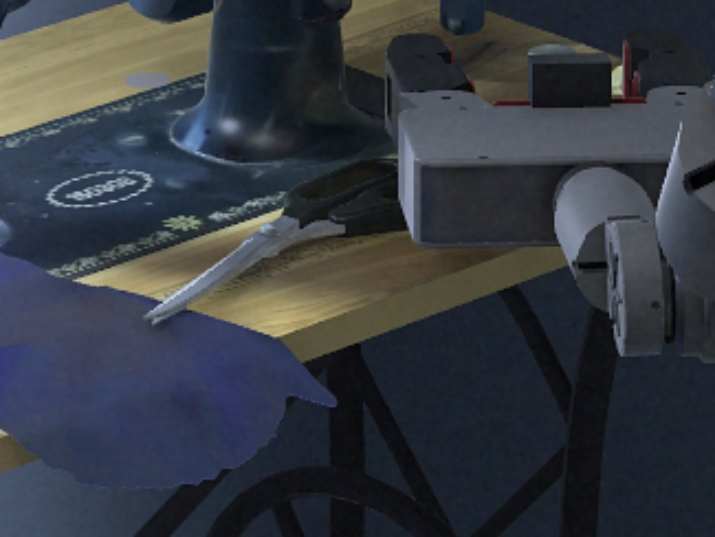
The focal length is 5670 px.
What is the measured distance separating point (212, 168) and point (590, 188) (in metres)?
0.408

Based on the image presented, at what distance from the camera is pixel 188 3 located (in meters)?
3.110

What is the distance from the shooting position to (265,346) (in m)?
2.831

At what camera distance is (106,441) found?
2751 millimetres

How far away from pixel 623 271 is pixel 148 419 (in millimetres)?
305

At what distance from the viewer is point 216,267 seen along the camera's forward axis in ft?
9.471

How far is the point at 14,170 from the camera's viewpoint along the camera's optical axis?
305.4 cm

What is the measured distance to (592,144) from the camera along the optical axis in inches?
109.51

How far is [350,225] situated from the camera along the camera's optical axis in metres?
2.958

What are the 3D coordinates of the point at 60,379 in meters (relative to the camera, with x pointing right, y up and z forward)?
(-0.146, -0.055, 2.787)

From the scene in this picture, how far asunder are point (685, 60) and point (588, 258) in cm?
34.9

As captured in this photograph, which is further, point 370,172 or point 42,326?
point 370,172

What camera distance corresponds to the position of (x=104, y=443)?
9.022 ft

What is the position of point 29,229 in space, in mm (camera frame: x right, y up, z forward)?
(-172, 20, 2975)

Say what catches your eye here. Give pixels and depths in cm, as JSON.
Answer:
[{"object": "dark sewing machine", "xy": [284, 102], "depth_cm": 306.8}, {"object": "blue fabric", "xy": [69, 355], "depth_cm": 280.7}]

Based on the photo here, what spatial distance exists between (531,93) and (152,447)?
275 mm
